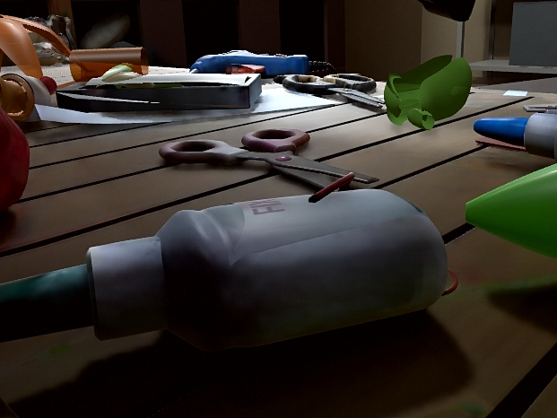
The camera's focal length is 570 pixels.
**how much deeper in the frame is the black handled scissors at 342,85 than the white squeeze bottle at 275,252
(Unit: inches)**
The black handled scissors at 342,85 is farther by 15.7 in.

**Find the depth of the gray rectangular container at 185,99. (Unit: inches)**
I'd say 16.7 in.

**Any idea how far the white squeeze bottle at 275,252 is from the black handled scissors at 342,85? (Unit: inches)**
I get 16.5 in.

**So which is further, the spot at pixel 136,333 or the spot at pixel 462,117?**
the spot at pixel 462,117

**How far off is the spot at pixel 236,303 from whoever took this picture? (Unit: inches)**
The camera is 4.3 in from the spot at pixel 236,303.

**Let me know the depth of the spot at pixel 249,204. (Unit: inches)**
Depth: 5.4 in.

**Compute the norm of the vector from the gray rectangular container at 185,99 to the spot at pixel 289,190. (Unit: inches)**
They're about 8.3 in apart.

